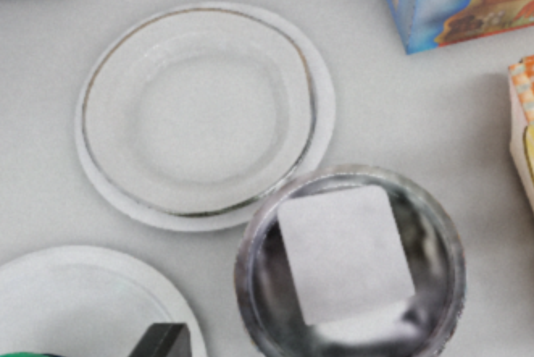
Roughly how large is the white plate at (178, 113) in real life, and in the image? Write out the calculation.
Actual size ≈ 15.7 cm
Edges: (82, 113), (314, 113)
Size in pixels = 314 − 82 = 232 px
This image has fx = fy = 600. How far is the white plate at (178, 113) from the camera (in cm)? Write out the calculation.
Depth = focal length × actual size ÷ size in pixels = 600 × 15.7 ÷ 232 = 40.6 cm
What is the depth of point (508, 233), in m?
0.400
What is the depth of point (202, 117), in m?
0.424
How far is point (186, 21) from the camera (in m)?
0.435
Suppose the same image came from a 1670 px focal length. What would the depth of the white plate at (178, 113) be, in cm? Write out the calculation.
Depth = focal length × actual size ÷ size in pixels = 1670 × 15.7 ÷ 232 = 113.0 cm
